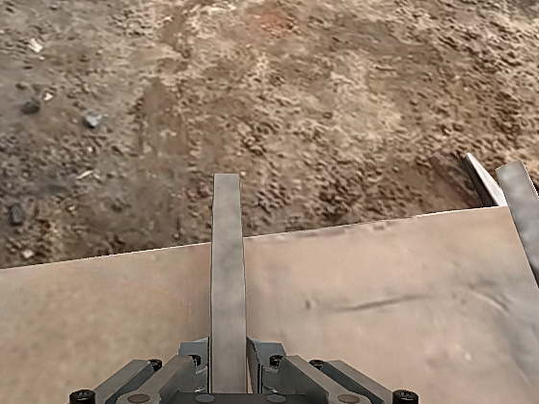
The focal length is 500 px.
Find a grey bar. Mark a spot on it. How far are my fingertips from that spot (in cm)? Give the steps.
Where the fingertips would meet: pixel (227, 341), depth ≈ 23.4 cm
Grey bar: pixel (229, 310), depth ≈ 22.8 cm
Ahead = object depth - fingertip depth = 22.8 - 23.4 = -0.6 cm
Right of the fingertips ≈ 0.1 cm
Down from the fingertips ≈ -1.6 cm
Total distance = √(ahead² + right² + down²) = √((-0.6)² + 0.1² + (-1.6)²) = 1.7 cm
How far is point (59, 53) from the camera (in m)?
0.579
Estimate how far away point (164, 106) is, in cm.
54.9
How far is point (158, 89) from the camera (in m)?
0.561
